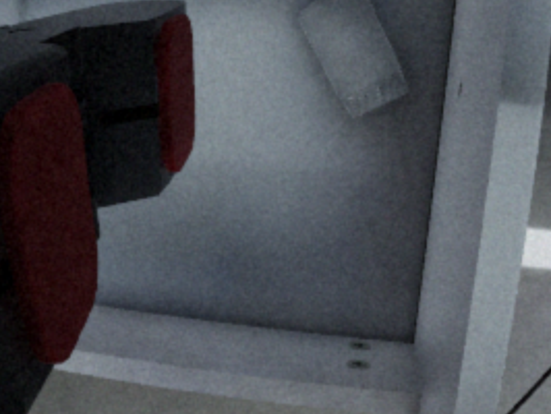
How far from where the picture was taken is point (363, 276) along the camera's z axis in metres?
0.412

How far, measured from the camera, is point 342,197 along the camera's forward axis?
1.334ft

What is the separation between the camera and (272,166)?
410 millimetres

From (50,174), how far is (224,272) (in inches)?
13.60

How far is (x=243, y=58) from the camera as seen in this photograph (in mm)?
404

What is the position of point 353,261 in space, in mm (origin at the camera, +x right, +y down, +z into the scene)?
(48, 34, 411)

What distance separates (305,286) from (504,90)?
233mm

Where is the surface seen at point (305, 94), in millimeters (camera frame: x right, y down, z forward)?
(17, -68, 401)

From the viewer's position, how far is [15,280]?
75 millimetres

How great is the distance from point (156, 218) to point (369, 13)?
0.184 meters

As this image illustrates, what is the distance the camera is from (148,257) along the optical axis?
431 mm

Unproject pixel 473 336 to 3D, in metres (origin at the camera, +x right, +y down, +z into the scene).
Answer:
(0.069, 0.046, 0.224)

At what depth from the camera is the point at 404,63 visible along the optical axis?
39.0 centimetres

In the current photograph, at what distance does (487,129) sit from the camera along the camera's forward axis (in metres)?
0.228

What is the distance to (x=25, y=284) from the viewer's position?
0.075 metres

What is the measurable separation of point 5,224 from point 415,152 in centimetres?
34.6
